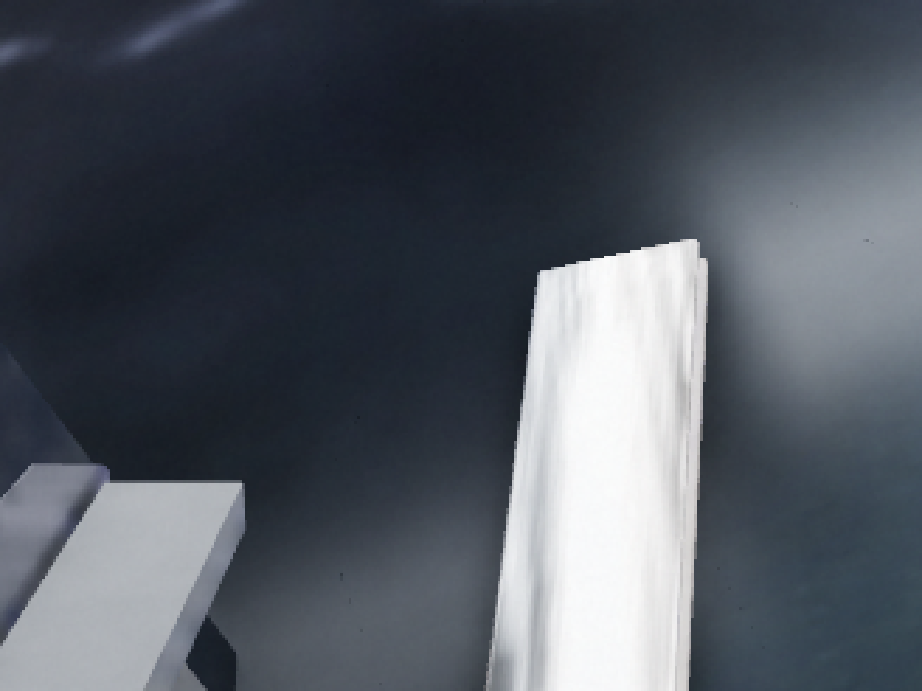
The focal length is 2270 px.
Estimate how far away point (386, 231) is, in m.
0.40
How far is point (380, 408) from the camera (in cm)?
36.1
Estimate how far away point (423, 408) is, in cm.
35.8
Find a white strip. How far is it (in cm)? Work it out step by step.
Pixel: (622, 383)
Endpoints: (506, 523), (697, 532)
Apparent size = √((697 − 506)² + (532 − 523)²) = 191 px
True size ≈ 2.8 cm
Distance from the camera = focal length × true size / apparent size = 2270 × 2.8 / 191 = 33.3 cm
